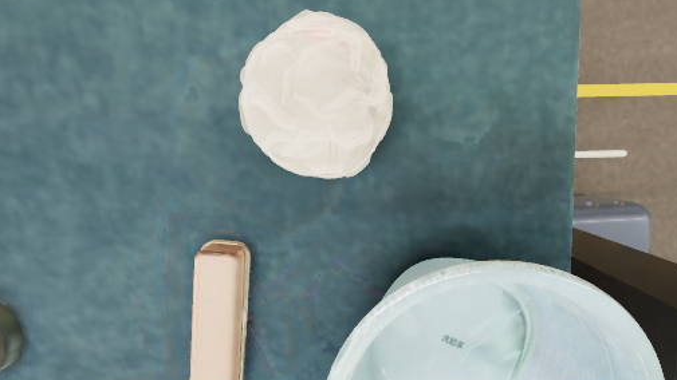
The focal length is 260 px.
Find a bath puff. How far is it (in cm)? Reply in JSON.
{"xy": [302, 66], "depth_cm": 17.3}
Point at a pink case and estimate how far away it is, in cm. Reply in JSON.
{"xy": [211, 336], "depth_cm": 26.1}
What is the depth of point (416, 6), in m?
0.258
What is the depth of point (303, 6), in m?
0.258
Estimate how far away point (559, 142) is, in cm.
26.8
